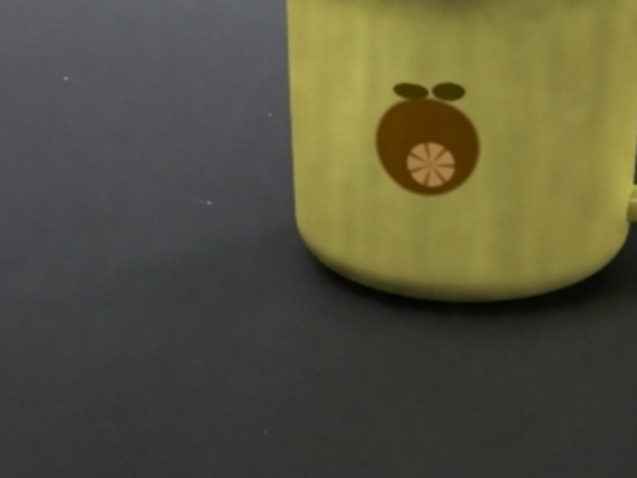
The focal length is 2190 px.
- I'm wondering how far the yellow mug at 513,94 is from point 472,202. Report lengths in inches. Roughly is fine.
= 1
- Along the viewing direction, how far away is the yellow mug at 513,94 in inches? Roughly is fine.
= 20
- checking depth order, point 518,309 or point 630,465 nearer the camera?
= point 630,465
